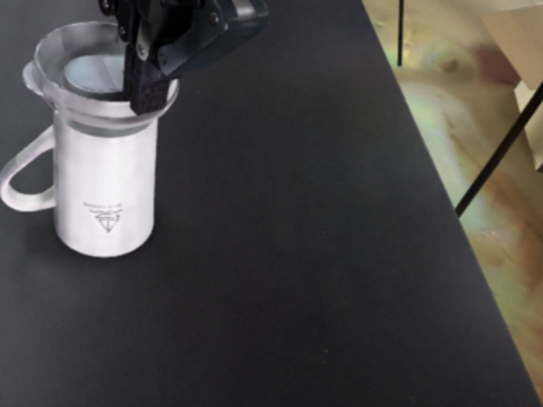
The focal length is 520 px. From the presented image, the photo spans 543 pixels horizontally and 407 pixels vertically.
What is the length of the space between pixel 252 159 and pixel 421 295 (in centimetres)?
21.4

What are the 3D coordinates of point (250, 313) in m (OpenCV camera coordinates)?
(-0.017, 0.090, 0.424)

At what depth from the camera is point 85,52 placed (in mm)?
347

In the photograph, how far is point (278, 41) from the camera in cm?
72.3

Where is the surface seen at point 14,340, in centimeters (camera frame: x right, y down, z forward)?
(-18.3, 9.8, 36.2)

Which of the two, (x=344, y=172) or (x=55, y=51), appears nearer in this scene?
(x=55, y=51)

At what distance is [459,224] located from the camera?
1.834 ft

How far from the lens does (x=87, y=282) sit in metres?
0.406

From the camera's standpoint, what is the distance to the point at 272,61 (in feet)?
2.246

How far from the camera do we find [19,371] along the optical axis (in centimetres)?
34.9

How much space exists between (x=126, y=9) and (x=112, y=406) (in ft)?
0.838

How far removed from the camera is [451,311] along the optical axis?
47.8cm

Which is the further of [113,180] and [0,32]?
[0,32]

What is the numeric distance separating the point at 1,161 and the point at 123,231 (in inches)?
6.03

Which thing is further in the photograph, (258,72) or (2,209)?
(258,72)

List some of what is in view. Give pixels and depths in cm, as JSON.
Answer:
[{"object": "white mug", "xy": [88, 208], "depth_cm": 38.5}]

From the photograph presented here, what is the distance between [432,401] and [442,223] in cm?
20.2

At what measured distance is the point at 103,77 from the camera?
32.2 cm
